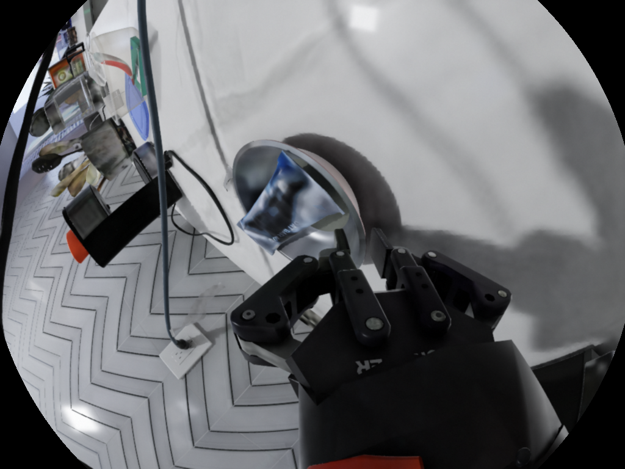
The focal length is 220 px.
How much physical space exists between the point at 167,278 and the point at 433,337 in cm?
30.5

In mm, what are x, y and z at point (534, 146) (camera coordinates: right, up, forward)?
(103, 41, 61)

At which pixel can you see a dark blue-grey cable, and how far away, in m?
(160, 156), 0.184 m

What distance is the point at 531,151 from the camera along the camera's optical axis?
63 millimetres

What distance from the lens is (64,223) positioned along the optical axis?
53.6 centimetres

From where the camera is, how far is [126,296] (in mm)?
440

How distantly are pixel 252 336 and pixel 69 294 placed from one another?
2.747ft

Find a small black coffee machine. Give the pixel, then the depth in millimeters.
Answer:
(107, 225), 314 millimeters

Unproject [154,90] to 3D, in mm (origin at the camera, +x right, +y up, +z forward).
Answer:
(-149, 135, 142)

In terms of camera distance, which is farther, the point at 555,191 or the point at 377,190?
the point at 377,190

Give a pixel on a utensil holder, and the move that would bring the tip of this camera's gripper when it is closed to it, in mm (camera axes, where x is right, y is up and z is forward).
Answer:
(102, 140), offset (-652, 282, 242)

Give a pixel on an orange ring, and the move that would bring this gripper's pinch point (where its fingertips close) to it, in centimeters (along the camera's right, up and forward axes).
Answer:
(80, 257), offset (-48.8, -4.1, 9.8)

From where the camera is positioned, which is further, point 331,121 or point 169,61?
point 169,61

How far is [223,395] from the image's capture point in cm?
35.3

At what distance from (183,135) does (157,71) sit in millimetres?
106

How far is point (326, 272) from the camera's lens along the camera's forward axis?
0.386ft

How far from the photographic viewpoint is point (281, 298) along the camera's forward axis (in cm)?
9.3

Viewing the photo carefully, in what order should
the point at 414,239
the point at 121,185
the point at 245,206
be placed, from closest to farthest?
1. the point at 414,239
2. the point at 245,206
3. the point at 121,185

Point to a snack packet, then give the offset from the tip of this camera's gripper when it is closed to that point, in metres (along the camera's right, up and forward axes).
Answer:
[298, 193], offset (-0.042, 0.029, -0.032)

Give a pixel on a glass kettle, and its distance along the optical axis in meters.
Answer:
(92,108), 0.378 meters

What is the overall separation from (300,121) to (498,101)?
12.1cm

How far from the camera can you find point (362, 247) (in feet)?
0.461

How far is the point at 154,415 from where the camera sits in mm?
288
